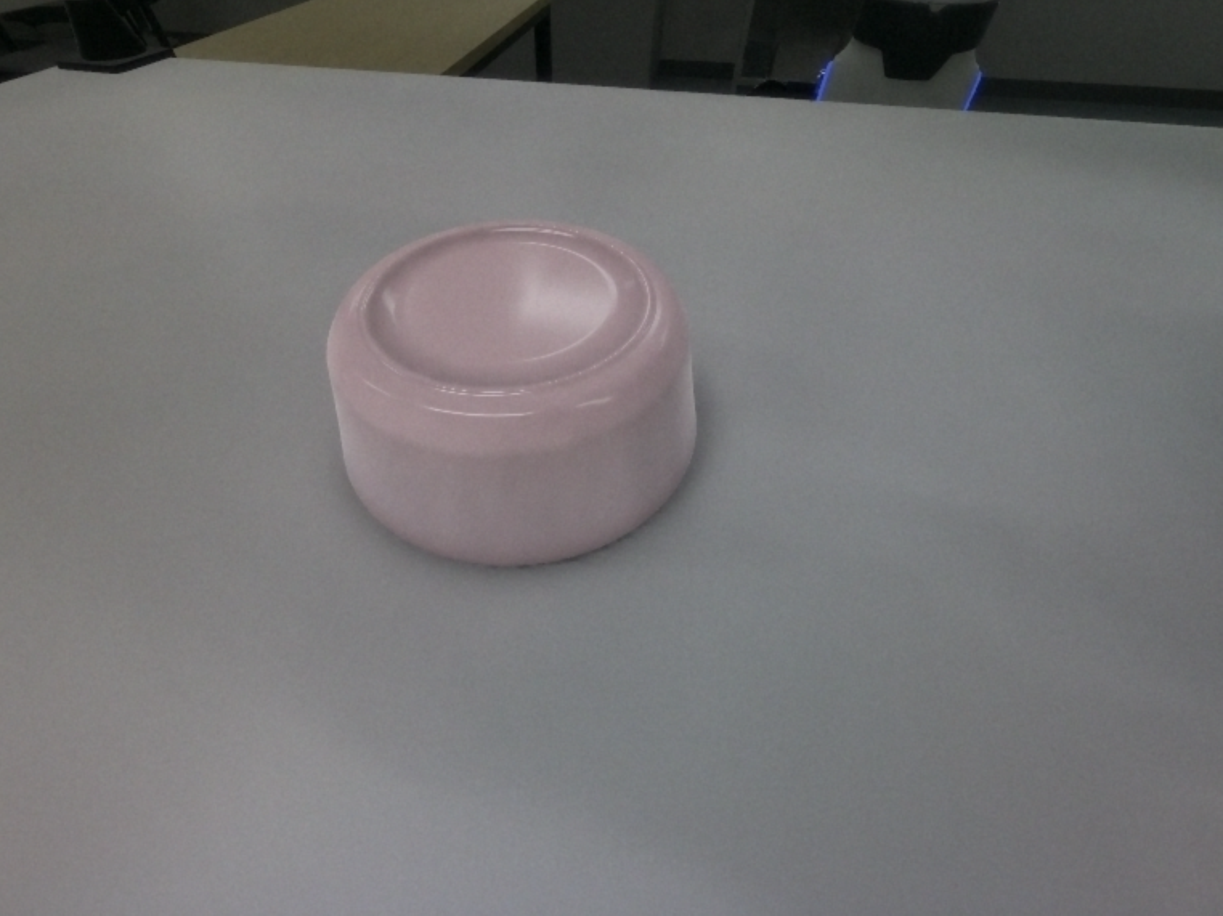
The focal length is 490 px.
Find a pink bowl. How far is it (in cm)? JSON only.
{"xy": [541, 421], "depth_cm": 10.9}
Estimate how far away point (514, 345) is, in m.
0.123
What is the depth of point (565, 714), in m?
0.112
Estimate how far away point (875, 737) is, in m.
0.109
